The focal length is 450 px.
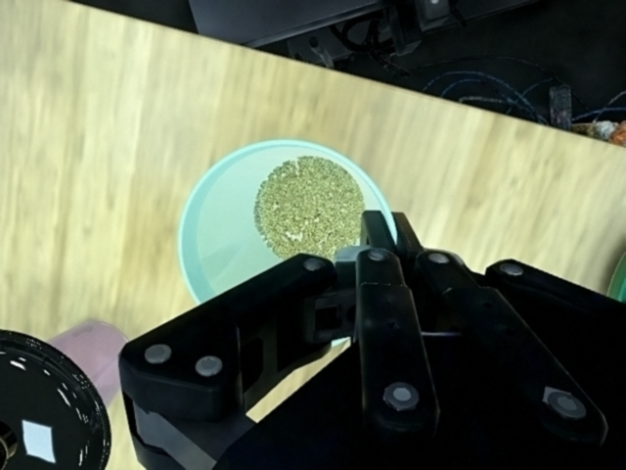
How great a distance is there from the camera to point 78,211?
325 millimetres

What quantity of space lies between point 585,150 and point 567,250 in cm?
6.4

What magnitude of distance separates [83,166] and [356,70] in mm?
832

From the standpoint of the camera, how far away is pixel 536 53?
986 millimetres

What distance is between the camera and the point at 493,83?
101.0 cm

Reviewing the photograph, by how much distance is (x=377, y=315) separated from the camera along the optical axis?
0.091 metres

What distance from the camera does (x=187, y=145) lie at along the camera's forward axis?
30.5 cm

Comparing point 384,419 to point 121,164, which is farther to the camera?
point 121,164

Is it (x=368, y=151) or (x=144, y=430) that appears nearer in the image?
(x=144, y=430)

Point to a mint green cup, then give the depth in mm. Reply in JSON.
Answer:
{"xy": [206, 227], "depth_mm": 176}

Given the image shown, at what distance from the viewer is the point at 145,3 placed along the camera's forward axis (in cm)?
105.0

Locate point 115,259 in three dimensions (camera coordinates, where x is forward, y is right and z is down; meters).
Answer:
(0.331, -0.145, 0.018)

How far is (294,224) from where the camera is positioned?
0.231 m

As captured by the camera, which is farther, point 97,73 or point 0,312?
point 0,312

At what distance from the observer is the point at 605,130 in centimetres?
91.2

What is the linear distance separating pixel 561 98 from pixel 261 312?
1.073m

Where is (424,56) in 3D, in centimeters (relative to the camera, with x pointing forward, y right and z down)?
(101.2, 24.9, -40.1)

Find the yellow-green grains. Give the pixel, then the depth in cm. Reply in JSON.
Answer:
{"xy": [308, 213], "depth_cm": 22.9}

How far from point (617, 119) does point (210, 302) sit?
46.08 inches
